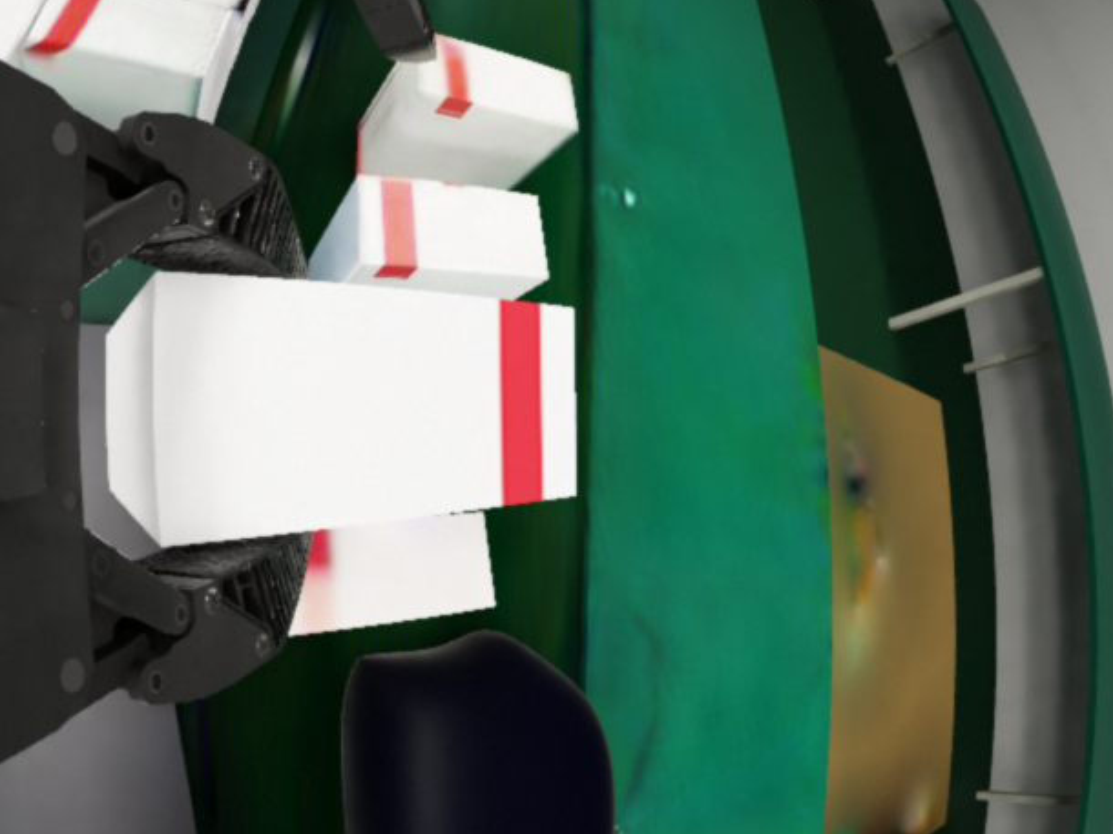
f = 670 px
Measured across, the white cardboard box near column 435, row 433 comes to sixty-two millimetres.
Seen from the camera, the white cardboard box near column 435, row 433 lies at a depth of one hundred eighty-two millimetres.
